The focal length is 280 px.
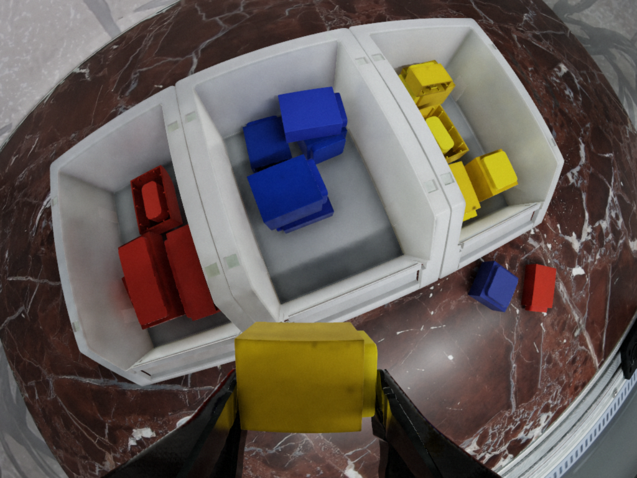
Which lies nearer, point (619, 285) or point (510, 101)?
point (510, 101)

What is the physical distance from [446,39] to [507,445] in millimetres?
398

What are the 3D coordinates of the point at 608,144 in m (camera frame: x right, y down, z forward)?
(0.440, -0.143, 0.241)

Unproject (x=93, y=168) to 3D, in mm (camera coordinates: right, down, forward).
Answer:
(-176, -55, 164)

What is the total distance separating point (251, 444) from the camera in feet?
0.631

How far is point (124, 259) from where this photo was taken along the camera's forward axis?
167 millimetres

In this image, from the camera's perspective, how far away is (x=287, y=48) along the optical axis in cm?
14.9

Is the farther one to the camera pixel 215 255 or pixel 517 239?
pixel 517 239

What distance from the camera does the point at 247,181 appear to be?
0.216 m

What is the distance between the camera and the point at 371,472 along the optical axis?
19.0 cm

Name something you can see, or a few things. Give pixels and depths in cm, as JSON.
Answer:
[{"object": "yellow toy brick", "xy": [308, 363], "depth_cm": 7.6}, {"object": "red toy brick", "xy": [544, 280], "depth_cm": 19.8}, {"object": "blue toy brick", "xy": [300, 119], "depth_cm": 17.2}]

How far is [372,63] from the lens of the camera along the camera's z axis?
0.149 meters

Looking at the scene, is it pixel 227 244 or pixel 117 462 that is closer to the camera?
pixel 227 244

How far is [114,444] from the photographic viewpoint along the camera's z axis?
18.4 centimetres

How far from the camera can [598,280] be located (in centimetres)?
21.5

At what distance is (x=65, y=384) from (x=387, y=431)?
345mm

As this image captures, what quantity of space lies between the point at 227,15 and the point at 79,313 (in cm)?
33.8

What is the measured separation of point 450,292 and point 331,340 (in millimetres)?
171
